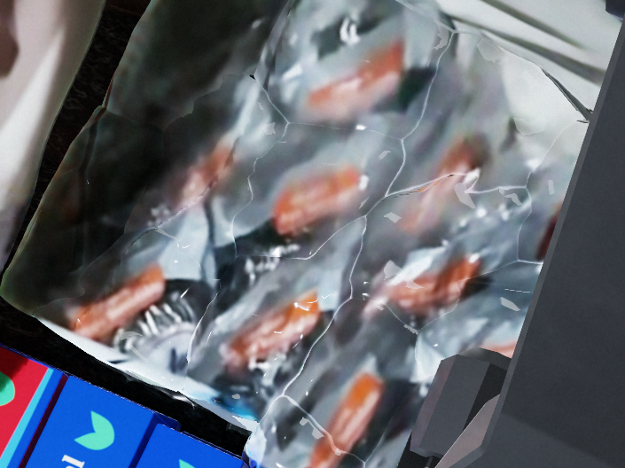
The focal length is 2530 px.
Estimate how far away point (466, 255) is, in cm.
91.6
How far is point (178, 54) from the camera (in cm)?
92.6
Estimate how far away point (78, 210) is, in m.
0.919
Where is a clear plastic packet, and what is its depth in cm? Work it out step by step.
Location: (208, 206)
Edges: (178, 246), (248, 74)
Size in pixels = sqrt((248 - 178)^2 + (246 - 74)^2) = 186 px
Real size ≈ 7.0 cm
Depth = focal length * real size / size in pixels = 2530 * 7.0 / 186 = 95.2 cm
